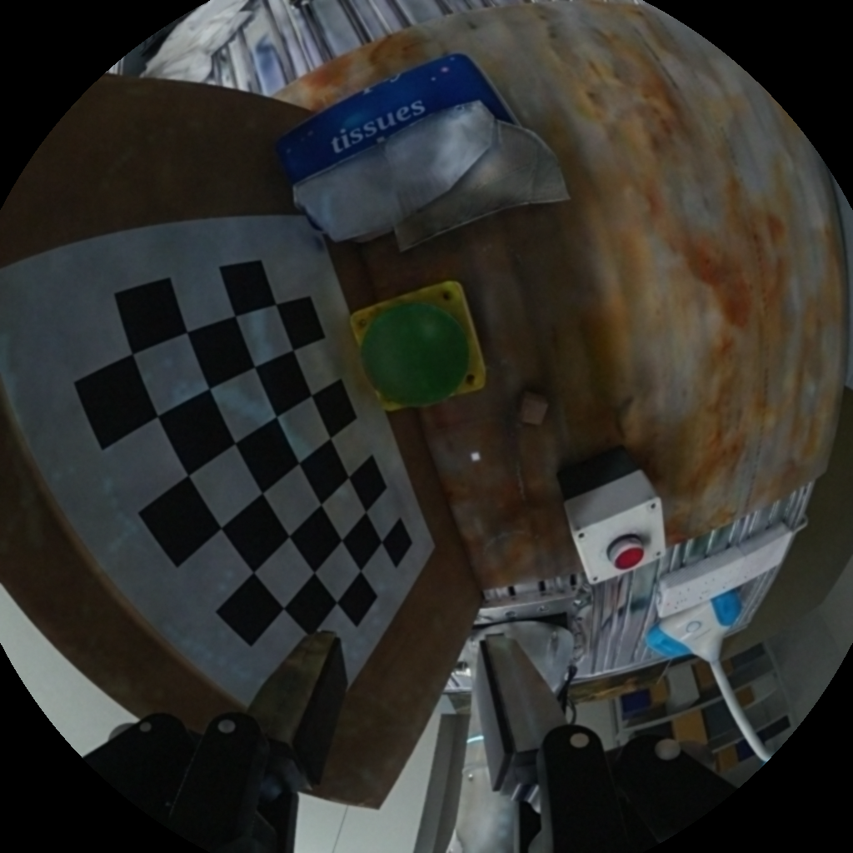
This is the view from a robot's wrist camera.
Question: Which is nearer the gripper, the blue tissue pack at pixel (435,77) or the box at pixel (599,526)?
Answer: The box

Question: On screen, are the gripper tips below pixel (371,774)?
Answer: No

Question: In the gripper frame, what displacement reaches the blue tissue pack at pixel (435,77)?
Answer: 0.4 inches to the right; 10.0 inches up; 1.9 inches forward

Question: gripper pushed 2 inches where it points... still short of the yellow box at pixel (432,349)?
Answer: Yes

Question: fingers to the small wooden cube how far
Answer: ~8.3 inches

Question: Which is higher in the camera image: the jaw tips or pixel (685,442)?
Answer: Pixel (685,442)

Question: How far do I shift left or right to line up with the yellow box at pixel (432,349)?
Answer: 0.3 inches to the right

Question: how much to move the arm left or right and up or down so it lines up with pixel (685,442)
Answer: 10.2 inches to the right; 1.5 inches up

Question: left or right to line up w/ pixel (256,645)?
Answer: Left

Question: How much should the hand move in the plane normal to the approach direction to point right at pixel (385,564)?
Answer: 1.0 inches to the left; 1.9 inches down

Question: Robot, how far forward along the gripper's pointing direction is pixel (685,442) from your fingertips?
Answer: ~7.3 inches

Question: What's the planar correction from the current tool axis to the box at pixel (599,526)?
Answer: 5.1 inches to the right; 0.7 inches down

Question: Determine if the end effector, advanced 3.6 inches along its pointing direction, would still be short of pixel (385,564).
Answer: Yes

